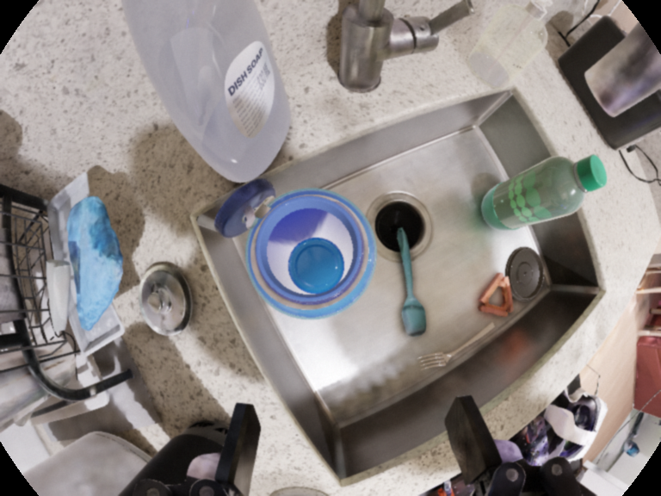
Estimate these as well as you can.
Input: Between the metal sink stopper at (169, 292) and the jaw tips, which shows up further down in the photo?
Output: The jaw tips.
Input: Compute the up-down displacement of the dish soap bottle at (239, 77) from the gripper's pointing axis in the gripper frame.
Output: Up by 15.9 centimeters.
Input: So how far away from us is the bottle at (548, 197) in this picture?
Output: 25.8 centimeters.
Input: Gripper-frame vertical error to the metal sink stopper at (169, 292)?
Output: Down by 3.2 centimeters.
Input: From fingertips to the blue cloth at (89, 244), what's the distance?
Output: 25.8 centimeters.
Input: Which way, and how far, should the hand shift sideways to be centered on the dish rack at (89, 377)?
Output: Left by 32.6 centimeters.
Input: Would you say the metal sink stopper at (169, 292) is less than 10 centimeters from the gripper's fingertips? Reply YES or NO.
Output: NO.
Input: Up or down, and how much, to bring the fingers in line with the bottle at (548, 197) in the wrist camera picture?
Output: Up by 7.2 centimeters.
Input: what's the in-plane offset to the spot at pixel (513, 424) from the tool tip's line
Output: Right by 25.0 centimeters, then down by 22.3 centimeters.
